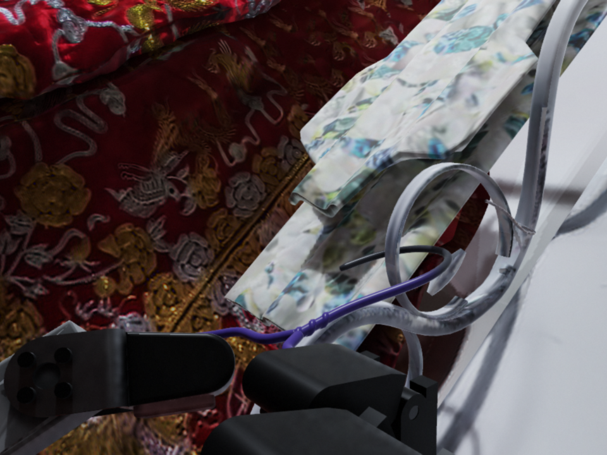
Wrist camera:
How much farther the purple tube at pixel <292, 337> is than the point at <136, 390> from the camera: 9 cm.
The point at <374, 45> has a depth from the camera of 62 cm.
From the look of it, the point at <196, 334> is 15 cm from the camera.
The point at <270, 376> appears at a camera distance of 14 cm.
The point at <270, 376> and the purple tube at pixel <292, 337> are 10 cm apart.
